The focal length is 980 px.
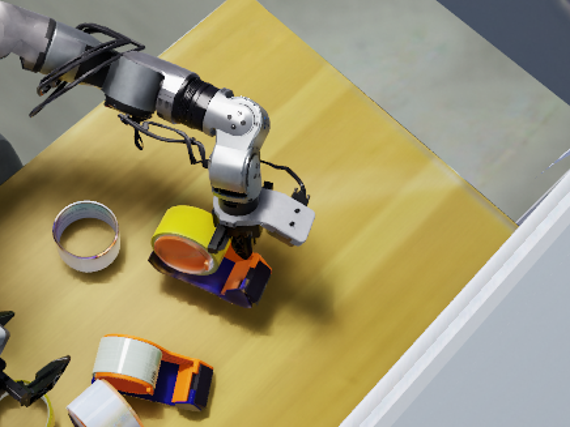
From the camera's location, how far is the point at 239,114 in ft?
3.63

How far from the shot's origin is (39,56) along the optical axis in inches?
43.33

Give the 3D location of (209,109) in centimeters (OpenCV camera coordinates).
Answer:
(-8.6, -11.9, 111.3)

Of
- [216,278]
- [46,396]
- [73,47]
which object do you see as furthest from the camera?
[216,278]

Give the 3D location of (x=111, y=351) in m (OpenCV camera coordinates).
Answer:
(-0.212, 0.170, 1.194)

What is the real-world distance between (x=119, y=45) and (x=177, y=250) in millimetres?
287

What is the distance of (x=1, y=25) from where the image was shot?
1.07m

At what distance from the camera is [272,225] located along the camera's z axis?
116.2 centimetres

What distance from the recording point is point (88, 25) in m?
1.16

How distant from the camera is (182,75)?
3.704ft

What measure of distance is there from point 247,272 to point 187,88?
0.27 metres

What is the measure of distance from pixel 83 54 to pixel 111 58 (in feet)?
0.13

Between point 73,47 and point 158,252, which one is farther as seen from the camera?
point 158,252

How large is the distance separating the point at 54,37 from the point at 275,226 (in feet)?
1.11

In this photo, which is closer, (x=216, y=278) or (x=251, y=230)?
(x=251, y=230)

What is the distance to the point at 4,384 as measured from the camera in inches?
39.20

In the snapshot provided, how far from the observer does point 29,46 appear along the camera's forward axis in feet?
3.59
